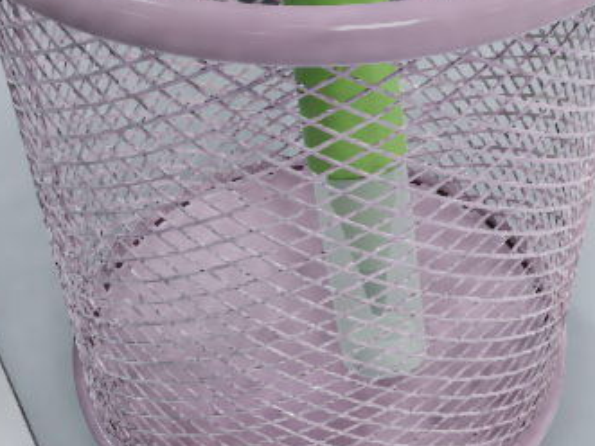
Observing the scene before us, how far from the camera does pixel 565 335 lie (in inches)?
7.62

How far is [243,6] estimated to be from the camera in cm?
10.3

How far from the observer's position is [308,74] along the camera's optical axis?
0.166 meters

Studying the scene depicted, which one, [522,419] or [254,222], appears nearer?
[522,419]

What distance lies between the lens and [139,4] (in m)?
0.104

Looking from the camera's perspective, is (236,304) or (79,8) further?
(236,304)

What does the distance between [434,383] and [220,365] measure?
1.35 inches

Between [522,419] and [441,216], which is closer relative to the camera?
[522,419]

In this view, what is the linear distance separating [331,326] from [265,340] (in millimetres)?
11

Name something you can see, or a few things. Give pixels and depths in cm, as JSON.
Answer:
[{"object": "pink pen holder", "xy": [218, 304], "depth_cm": 20.1}]

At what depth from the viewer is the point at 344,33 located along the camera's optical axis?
0.101 meters

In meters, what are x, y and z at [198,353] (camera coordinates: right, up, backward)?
(-0.016, -0.021, -0.195)

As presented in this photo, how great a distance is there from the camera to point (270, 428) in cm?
18.4

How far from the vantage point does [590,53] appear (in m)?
0.123

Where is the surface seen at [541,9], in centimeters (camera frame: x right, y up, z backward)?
(2.2, 1.9, -10.5)

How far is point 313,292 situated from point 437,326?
2.2 centimetres

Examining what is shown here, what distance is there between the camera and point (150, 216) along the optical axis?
0.213 meters
